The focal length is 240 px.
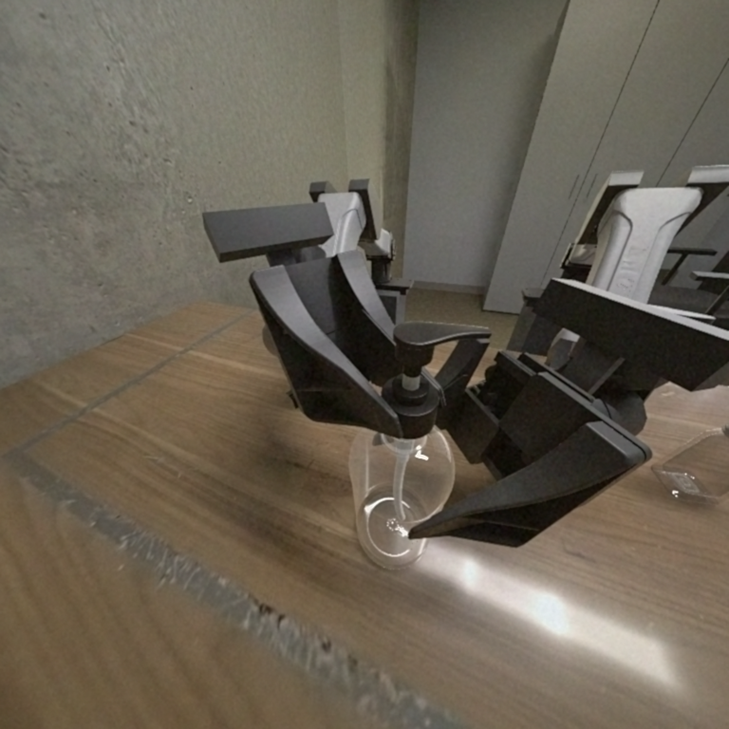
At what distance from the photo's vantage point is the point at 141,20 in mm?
508

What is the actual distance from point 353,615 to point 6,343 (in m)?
0.737

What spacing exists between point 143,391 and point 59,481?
0.514 ft

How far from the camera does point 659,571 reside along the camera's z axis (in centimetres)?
20.2

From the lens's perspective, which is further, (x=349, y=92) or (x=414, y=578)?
(x=349, y=92)

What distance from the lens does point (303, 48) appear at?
2.963 feet

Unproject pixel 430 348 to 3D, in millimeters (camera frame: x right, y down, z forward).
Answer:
(27, -6, 97)

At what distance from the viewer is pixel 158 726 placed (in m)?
0.154

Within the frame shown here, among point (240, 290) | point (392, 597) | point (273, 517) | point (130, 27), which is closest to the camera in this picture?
point (392, 597)

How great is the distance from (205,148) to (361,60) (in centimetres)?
123.7

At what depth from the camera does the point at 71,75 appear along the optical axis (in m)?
0.441

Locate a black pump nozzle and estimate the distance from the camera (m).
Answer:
[402,395], 0.113 m

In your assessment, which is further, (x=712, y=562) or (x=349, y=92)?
(x=349, y=92)

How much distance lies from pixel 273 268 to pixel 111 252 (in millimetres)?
686

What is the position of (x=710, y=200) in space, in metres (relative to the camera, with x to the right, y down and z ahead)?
(0.350, -0.166, 0.240)

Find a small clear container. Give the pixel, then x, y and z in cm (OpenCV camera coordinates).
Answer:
(707,475), at (31.7, 10.2, 21.9)

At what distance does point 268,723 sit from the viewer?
6.02 inches

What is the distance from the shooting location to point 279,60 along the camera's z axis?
2.699 feet

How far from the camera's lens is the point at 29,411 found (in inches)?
15.22
